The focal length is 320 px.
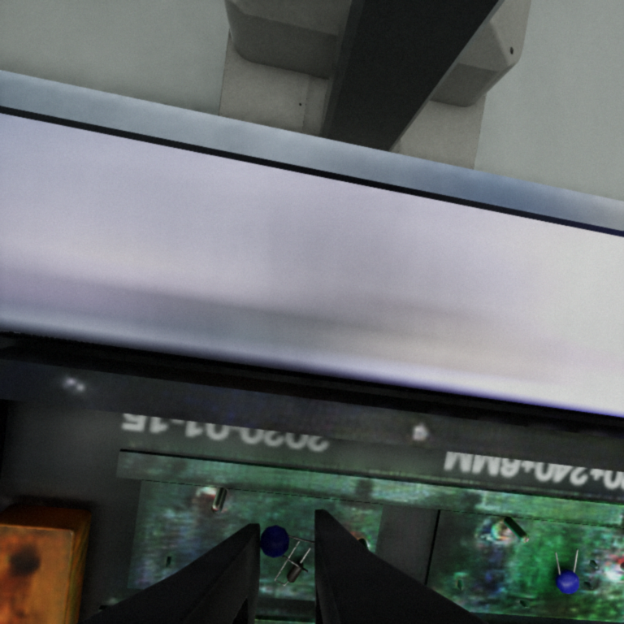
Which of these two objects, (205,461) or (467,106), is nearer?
(205,461)

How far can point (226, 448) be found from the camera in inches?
3.45

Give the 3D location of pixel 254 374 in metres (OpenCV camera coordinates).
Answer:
(-0.016, 0.017, 0.087)

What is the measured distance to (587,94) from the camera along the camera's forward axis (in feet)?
2.930

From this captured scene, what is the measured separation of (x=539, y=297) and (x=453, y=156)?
2.126ft

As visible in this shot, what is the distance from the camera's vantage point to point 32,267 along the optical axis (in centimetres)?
7.5

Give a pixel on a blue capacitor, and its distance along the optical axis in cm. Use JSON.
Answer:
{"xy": [570, 581], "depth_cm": 9.3}

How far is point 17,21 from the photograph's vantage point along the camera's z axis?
76.3cm

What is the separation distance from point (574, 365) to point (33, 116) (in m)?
0.152

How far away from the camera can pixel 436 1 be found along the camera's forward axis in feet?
0.848

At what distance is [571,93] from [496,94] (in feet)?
0.735

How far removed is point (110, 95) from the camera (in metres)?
0.233

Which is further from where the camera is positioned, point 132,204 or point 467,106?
point 467,106

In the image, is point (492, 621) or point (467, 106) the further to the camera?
point (467, 106)

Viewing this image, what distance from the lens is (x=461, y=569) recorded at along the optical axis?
0.094 metres

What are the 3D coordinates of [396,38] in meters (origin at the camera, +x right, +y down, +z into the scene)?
(0.081, -0.260, 0.300)

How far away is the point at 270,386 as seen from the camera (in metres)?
0.082

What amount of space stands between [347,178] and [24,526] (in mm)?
118
